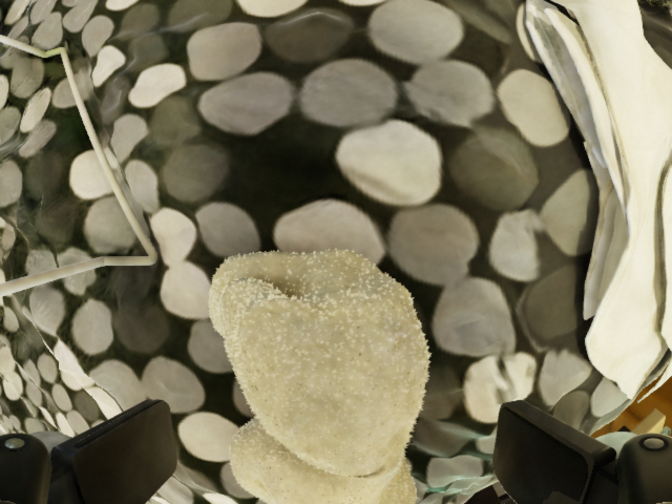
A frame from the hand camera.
The depth of the beige plush toy located at x=310, y=361 is 0.096 meters.
Along the camera's viewing axis, the white wire rack located at x=123, y=202 is 0.175 meters out.
The offset in depth of the surface at x=657, y=336 relative to the surface at x=587, y=105 is 0.026 meters.
Along the camera's viewing axis, the surface at x=437, y=107 is 0.148 meters out.
The photo places the surface at x=229, y=54 at a depth of 0.163 meters.
The camera is separated from the surface at x=396, y=107 by 0.153 meters.
